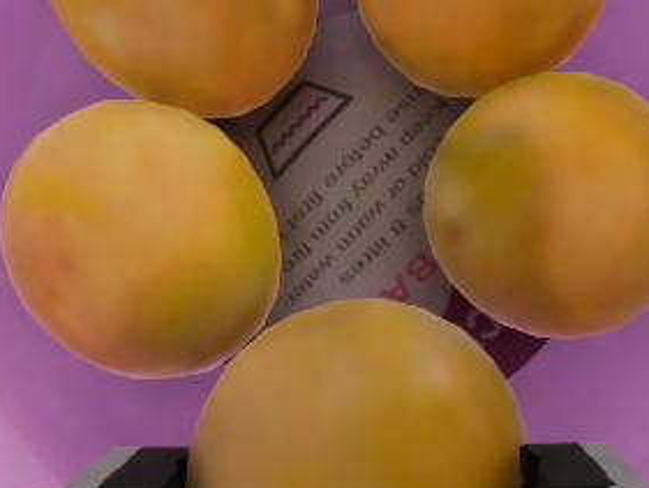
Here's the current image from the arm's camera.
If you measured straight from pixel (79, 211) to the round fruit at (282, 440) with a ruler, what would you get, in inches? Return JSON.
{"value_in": 2.5}
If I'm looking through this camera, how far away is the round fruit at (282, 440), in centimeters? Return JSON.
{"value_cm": 6.8}
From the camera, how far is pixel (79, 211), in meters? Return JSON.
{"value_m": 0.104}
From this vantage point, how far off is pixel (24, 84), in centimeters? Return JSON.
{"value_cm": 16.5}
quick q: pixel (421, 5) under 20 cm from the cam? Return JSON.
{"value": true}
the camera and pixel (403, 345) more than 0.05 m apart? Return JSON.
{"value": true}
